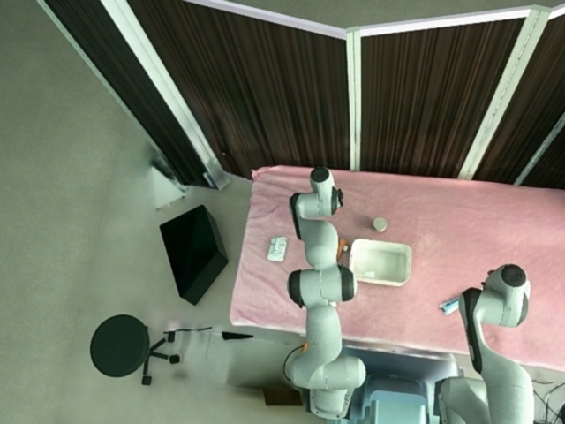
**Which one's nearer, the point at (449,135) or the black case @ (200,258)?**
the point at (449,135)

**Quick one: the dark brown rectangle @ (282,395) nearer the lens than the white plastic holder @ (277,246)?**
nope

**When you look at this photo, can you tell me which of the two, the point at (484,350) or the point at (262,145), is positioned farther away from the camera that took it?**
the point at (262,145)

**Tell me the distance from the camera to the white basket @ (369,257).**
about 2.23 m

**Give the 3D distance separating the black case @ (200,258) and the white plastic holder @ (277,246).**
about 0.71 m

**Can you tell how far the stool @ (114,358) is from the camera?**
about 2.51 m

